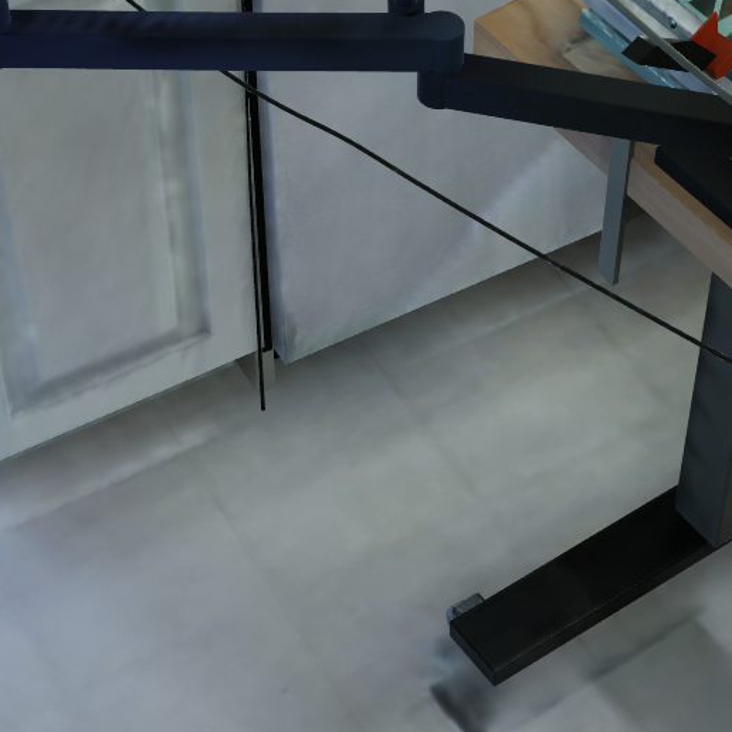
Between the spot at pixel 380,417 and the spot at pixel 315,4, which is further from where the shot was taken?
I'd go with the spot at pixel 380,417.
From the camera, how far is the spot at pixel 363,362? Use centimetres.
Depth: 235 centimeters.
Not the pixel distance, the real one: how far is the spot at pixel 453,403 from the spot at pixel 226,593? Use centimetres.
roughly 32 centimeters
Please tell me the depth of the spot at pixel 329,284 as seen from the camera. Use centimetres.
About 216 centimeters.
